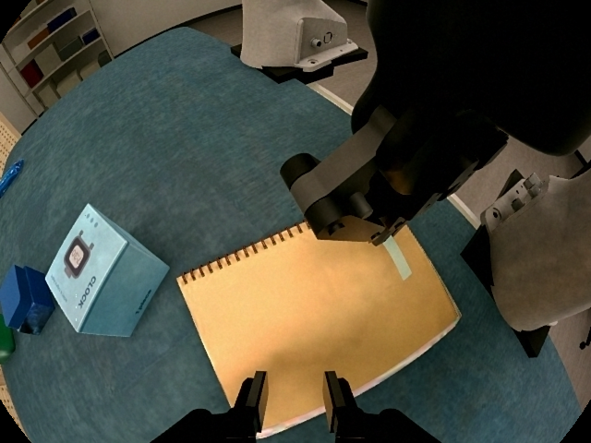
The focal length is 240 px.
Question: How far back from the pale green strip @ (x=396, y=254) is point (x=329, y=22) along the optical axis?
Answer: The camera's distance to point (x=329, y=22) is greater than its distance to the pale green strip @ (x=396, y=254) by 14.2 centimeters.

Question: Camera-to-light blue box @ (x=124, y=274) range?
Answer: The distance between the lens and the light blue box @ (x=124, y=274) is 14.1 centimeters.

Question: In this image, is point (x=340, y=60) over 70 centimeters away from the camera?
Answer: no

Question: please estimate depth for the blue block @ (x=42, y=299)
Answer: The image puts the blue block @ (x=42, y=299) at a depth of 15.3 centimeters.

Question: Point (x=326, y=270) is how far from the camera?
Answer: From the lens, point (x=326, y=270) is about 19.0 centimeters away.

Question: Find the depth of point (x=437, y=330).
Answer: Along the camera's viewing axis, point (x=437, y=330) is 16.5 centimeters out.

